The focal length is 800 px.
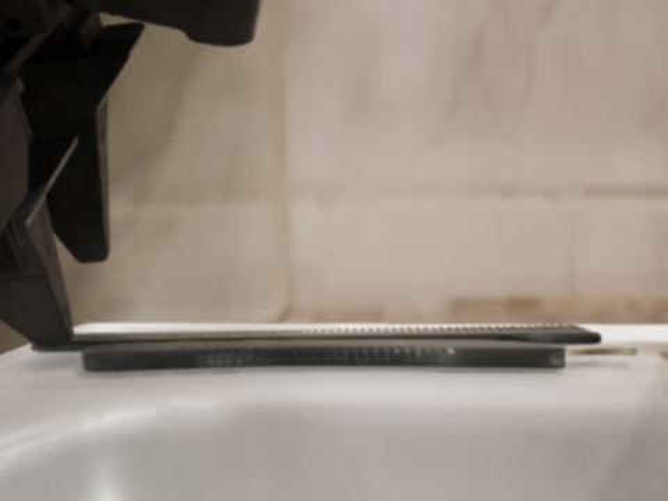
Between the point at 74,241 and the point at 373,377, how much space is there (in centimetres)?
12.0

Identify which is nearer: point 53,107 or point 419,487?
point 419,487

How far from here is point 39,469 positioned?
0.559ft

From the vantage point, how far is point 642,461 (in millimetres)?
190

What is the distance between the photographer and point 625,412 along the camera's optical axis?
7.52 inches

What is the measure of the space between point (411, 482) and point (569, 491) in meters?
0.037

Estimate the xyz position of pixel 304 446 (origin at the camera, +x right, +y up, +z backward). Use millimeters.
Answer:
(-8, -49, -201)

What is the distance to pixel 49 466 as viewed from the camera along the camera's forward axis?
0.567 ft

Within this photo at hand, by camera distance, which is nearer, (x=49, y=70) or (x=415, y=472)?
(x=415, y=472)

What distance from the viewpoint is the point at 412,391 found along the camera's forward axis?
0.659 ft

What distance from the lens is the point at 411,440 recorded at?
0.198 m

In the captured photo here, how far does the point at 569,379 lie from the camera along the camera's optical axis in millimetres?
204

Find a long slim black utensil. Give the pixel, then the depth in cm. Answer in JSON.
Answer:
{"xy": [489, 351], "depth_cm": 21.1}

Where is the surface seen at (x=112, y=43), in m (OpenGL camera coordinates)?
(-0.069, 0.064, -0.245)

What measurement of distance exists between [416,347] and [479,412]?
2.6 centimetres

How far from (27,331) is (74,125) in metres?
0.066

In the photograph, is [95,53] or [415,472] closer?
[415,472]

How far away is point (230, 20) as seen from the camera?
0.591 feet
